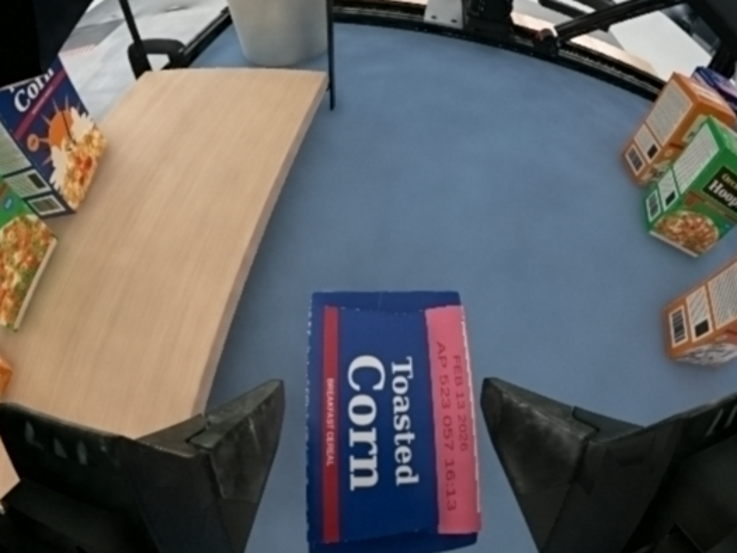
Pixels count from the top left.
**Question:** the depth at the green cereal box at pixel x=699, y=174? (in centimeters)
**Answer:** 19.7 cm from the camera.

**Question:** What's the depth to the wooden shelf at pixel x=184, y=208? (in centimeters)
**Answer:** Its depth is about 20.6 cm.

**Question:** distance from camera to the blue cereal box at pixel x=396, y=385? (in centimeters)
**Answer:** Roughly 9.1 cm.

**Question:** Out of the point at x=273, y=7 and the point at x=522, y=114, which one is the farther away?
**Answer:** That's the point at x=522, y=114.

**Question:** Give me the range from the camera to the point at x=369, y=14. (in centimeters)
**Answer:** Looks like 39.4 cm.

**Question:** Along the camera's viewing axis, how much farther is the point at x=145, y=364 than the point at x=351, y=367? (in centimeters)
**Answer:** About 6.8 cm further away.

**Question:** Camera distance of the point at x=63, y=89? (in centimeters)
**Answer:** Around 16.8 cm.

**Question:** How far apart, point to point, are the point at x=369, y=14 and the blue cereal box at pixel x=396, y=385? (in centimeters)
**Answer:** Looks like 47.8 cm.

